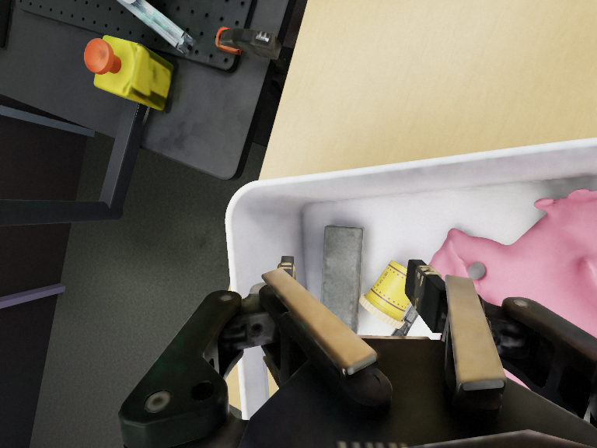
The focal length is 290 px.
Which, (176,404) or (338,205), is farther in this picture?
(338,205)

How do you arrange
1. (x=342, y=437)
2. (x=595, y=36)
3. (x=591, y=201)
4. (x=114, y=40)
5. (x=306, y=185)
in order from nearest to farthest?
(x=342, y=437) < (x=306, y=185) < (x=591, y=201) < (x=595, y=36) < (x=114, y=40)

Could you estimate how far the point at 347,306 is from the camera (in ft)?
1.045

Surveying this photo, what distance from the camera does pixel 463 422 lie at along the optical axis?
67 millimetres

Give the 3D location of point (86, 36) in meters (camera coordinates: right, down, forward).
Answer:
(-0.360, -0.319, 0.496)

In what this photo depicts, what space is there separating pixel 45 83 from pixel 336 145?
1.840ft

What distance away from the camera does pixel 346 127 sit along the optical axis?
0.340 metres

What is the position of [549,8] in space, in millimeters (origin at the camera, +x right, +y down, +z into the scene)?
(239, -205, 279)

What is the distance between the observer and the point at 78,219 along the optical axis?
42.8 cm

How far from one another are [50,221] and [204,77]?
29.3 cm

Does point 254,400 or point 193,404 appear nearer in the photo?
point 193,404

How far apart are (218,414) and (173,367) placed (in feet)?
0.061

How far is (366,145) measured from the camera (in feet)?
1.098

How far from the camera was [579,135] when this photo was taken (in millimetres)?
278

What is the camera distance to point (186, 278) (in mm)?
1590

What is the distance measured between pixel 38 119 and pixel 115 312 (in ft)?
3.612

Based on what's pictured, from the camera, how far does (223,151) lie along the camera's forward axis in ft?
1.439
